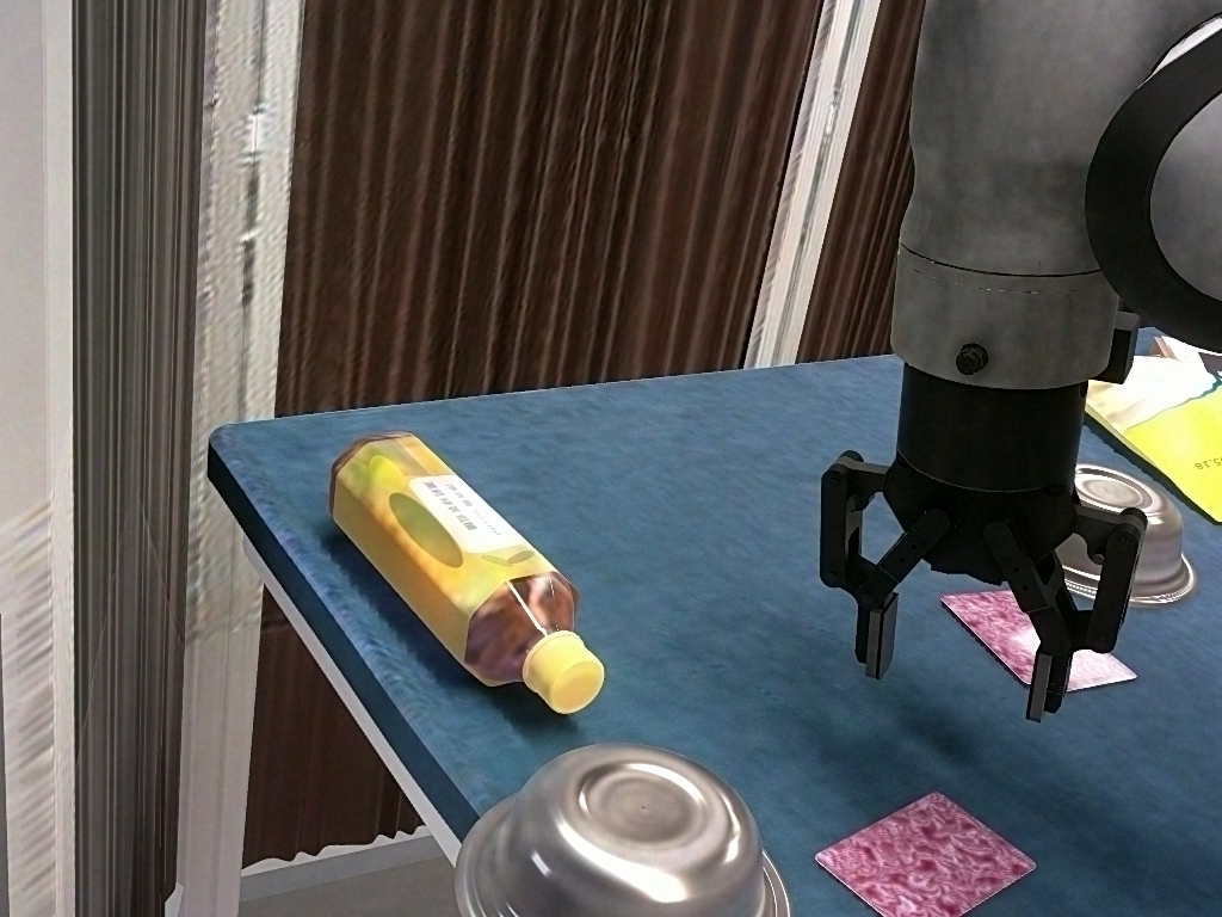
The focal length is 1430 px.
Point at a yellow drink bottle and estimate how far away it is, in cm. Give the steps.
Pixel: (411, 490)
Edges: (402, 598), (491, 508)
Size in the image = √((491 - 402)² + (598 - 508)²) = 127 px
True size ≈ 6.1 cm
Depth = focal length × true size / size in the image = 1430 × 6.1 / 127 = 68.7 cm
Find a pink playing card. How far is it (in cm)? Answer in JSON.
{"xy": [970, 868], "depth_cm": 61.1}
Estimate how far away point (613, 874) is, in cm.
51.5
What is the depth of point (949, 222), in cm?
54.4
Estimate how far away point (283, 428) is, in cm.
88.3
